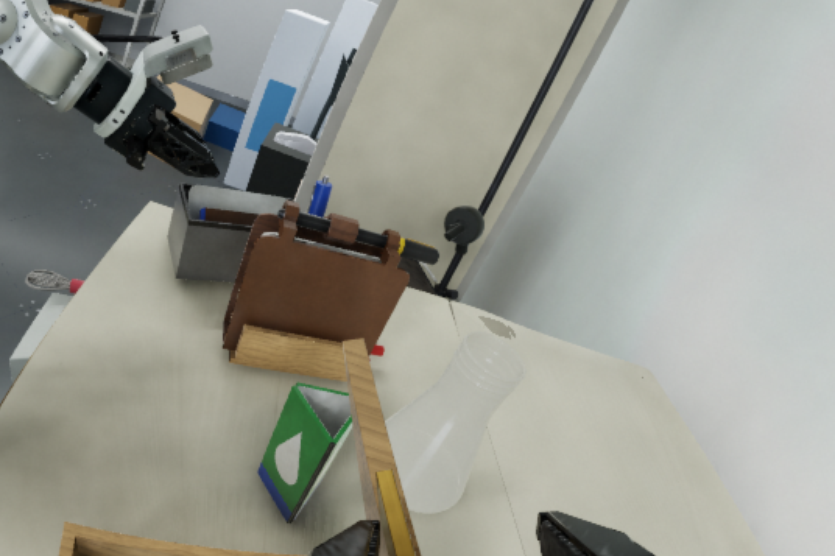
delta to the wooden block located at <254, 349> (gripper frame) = left: 137 mm; down: 60 mm; forward: 293 mm
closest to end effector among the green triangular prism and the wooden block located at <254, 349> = the green triangular prism
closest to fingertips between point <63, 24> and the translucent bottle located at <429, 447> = the translucent bottle
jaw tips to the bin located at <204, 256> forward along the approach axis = 361 mm
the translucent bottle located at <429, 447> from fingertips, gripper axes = right: 1 mm; down: 109 mm; forward: 230 mm
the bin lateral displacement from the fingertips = left: 206 mm
